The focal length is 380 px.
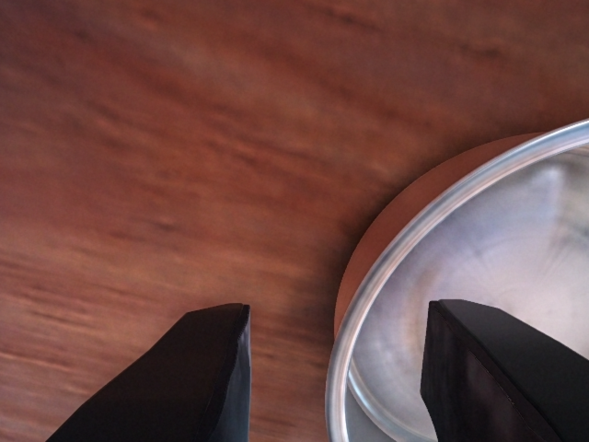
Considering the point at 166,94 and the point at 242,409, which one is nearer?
the point at 242,409

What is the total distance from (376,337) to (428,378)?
2.4 centimetres

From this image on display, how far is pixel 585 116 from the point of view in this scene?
0.081 m

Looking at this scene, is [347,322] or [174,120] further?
[174,120]

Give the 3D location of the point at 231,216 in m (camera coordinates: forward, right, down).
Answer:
(0.087, -0.015, -0.001)

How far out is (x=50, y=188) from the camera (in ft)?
0.281

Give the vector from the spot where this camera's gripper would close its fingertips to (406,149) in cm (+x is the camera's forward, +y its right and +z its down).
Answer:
(0.9, 1.6, -4.1)

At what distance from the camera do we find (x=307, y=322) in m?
0.095

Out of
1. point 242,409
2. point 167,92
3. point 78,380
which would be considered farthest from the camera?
point 78,380

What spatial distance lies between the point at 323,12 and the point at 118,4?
0.041m

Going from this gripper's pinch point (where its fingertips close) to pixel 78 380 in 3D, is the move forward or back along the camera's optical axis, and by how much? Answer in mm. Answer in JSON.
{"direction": "forward", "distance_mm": 27}

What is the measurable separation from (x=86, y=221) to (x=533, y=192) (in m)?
0.102

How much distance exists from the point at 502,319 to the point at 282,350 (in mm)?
55

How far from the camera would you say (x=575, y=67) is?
0.256ft

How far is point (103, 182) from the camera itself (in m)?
0.085

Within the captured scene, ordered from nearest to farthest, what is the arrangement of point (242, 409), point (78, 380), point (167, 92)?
point (242, 409) < point (167, 92) < point (78, 380)

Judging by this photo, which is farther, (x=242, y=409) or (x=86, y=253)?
(x=86, y=253)

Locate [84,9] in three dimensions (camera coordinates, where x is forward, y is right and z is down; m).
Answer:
(0.075, -0.042, -0.042)

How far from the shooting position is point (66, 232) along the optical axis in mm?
89

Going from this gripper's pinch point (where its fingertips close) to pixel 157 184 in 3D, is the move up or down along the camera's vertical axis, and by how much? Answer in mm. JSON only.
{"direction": "up", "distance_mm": 33}

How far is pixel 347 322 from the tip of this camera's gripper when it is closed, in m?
0.015

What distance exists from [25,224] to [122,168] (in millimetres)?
28

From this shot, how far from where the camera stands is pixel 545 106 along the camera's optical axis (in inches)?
3.16

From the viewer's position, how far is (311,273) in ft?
0.300

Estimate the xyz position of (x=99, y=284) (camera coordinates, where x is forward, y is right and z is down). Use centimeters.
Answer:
(9.3, -4.8, 1.6)

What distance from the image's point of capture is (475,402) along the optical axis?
0.165 feet
